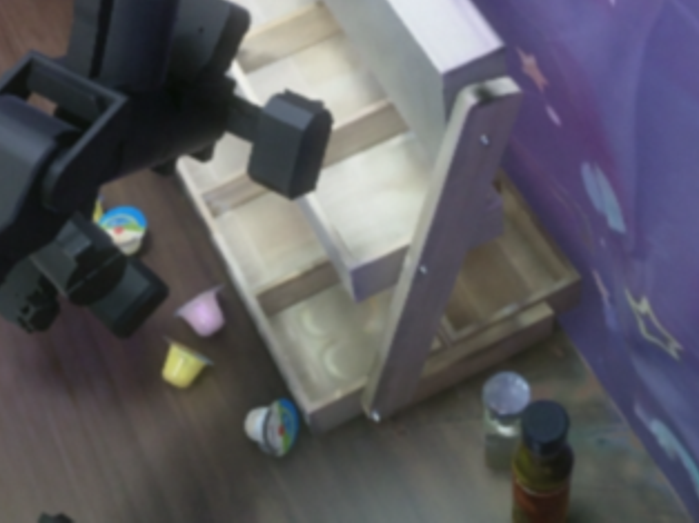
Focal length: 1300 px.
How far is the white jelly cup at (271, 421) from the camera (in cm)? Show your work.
True size ≈ 4.3 cm
Edges: (259, 409), (292, 442)
Size in pixels = √((292 − 259)² + (442 − 409)²) = 47 px
Depth = focal length × true size / size in pixels = 1300 × 4.3 / 47 = 118.9 cm
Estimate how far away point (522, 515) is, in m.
1.046
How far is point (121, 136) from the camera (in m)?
0.736
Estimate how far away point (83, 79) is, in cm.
73.8
